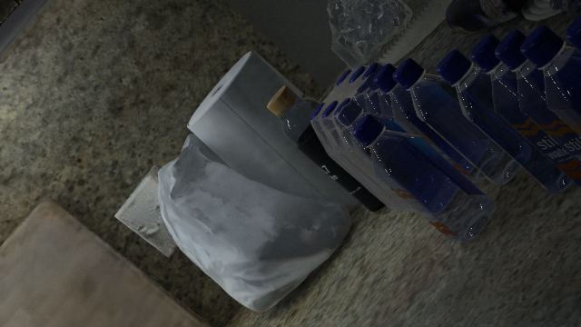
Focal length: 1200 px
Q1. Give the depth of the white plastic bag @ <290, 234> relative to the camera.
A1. About 1.76 m

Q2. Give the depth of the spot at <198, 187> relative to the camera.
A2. About 1.81 m

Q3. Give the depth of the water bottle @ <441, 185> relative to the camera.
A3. About 1.33 m

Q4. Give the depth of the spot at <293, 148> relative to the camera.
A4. About 1.84 m

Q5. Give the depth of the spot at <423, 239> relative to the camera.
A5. About 1.49 m

